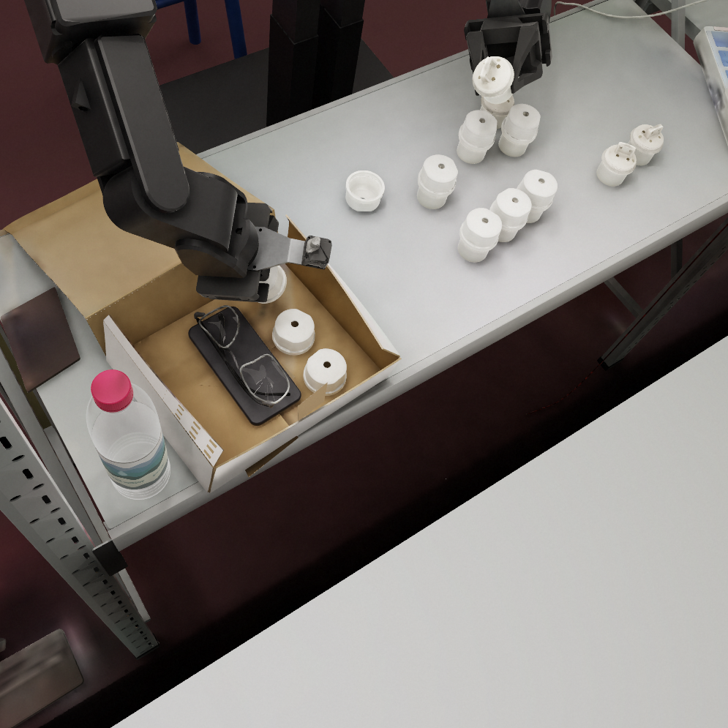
Q: Please give distance of the white lamp holder at (x=485, y=238) from the clear water bottle at (x=138, y=444). Measure in inches. Reply in plain English.
A: The white lamp holder at (x=485, y=238) and the clear water bottle at (x=138, y=444) are 19.7 inches apart.
Q: How far is the white lamp holder at (x=485, y=238) from where the picture was taken, in inches? Reply in plain English.
A: The camera is separated from the white lamp holder at (x=485, y=238) by 39.0 inches.
Q: At what distance from the camera does the clear water bottle at (x=138, y=444) appear, in inches? Reply in plain English.
A: Along the camera's viewing axis, the clear water bottle at (x=138, y=444) is 28.2 inches out.
Q: Camera distance of point (x=63, y=132), in inches? Reply in plain English.
A: Relative to the camera, point (x=63, y=132) sits at a depth of 77.5 inches.
Q: i need the depth for the eyeglasses at (x=262, y=374)
Measure in inches. Reply in plain English.
A: The depth at the eyeglasses at (x=262, y=374) is 35.1 inches.
Q: What's the extra depth of point (x=14, y=51) beyond point (x=530, y=242), in inches? Reply in plain English.
A: In this image, point (x=14, y=51) is behind point (x=530, y=242) by roughly 39.0 inches.
